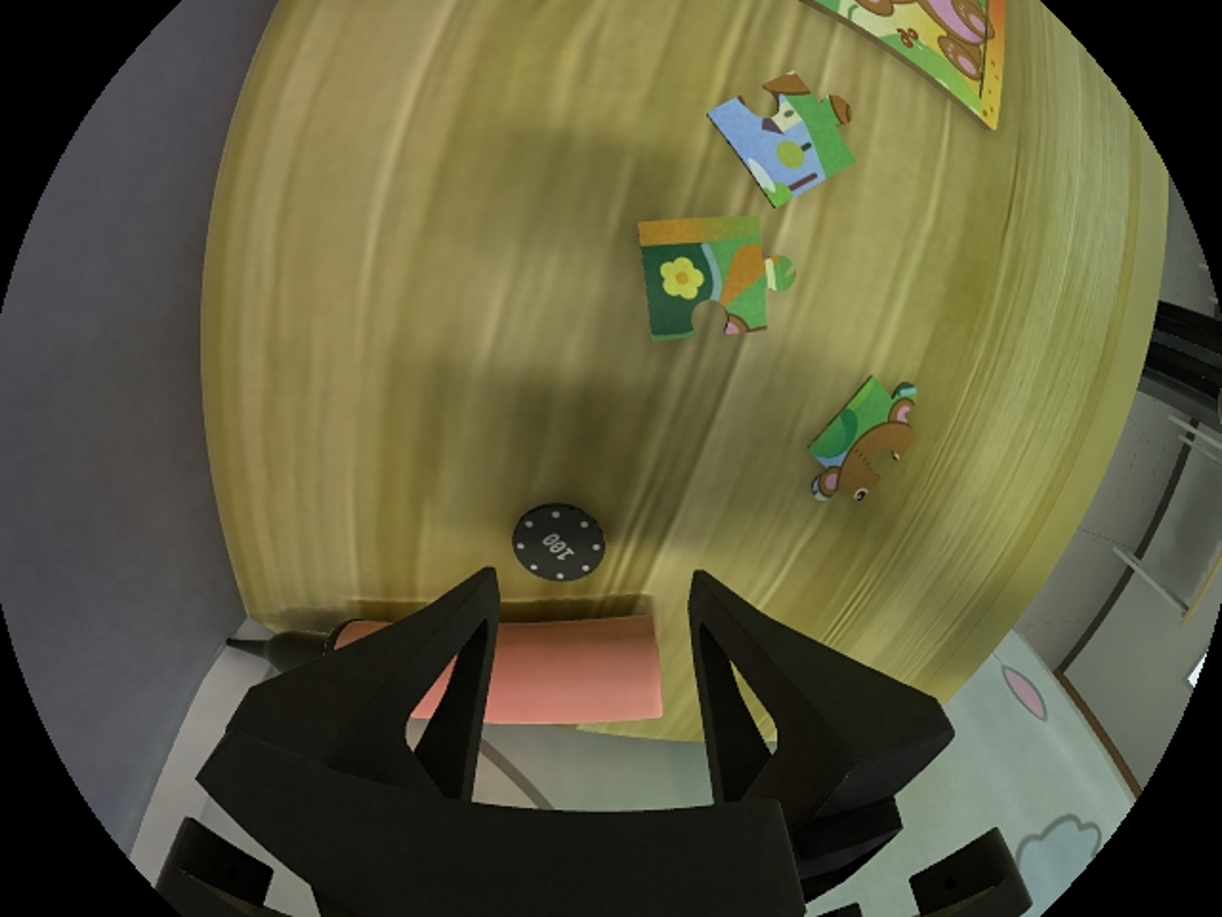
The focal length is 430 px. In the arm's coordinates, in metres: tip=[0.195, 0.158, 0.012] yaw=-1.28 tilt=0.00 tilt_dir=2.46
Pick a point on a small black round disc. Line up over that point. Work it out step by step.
Small black round disc: at (548, 551)
Going straight down, the gripper lands at: (597, 486)
Gap right in the image ≈ -0.020 m
Gap up in the image ≈ -0.029 m
Image right, in the arm's axes = (cos(yaw), sin(yaw)) = (cos(-1.28), sin(-1.28)) = (0.287, -0.958)
Image up, in the arm's axes = (-sin(yaw), cos(yaw)) = (0.958, 0.287)
Move = gap right · image right + gap up · image up = -0.020 · (0.287, -0.958) + (-0.029) · (0.958, 0.287) = (-0.034, 0.011) m
New position = tip + move = (0.195, 0.158) + (-0.034, 0.011) = (0.161, 0.169) m
Length of the move = √((-0.034)² + 0.011²) = 0.036 m
Lined up to begin with (within 0.02 m)? 0.036 ≥ 0.02, so no
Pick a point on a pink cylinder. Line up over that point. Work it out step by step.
Pink cylinder: at (577, 665)
Going straight down, the gripper lands at: (597, 486)
Gap right in the image ≈ -0.007 m
Gap up in the image ≈ -0.063 m
Image right, in the arm's axes = (cos(yaw), sin(yaw)) = (cos(-1.28), sin(-1.28)) = (0.287, -0.958)
Image up, in the arm's axes = (-sin(yaw), cos(yaw)) = (0.958, 0.287)
Move = gap right · image right + gap up · image up = -0.007 · (0.287, -0.958) + (-0.063) · (0.958, 0.287) = (-0.062, -0.011) m
New position = tip + move = (0.195, 0.158) + (-0.062, -0.011) = (0.133, 0.147) m
Length of the move = √((-0.062)² + (-0.011)²) = 0.063 m
Lined up to begin with (within 0.02 m)? 0.063 ≥ 0.02, so no
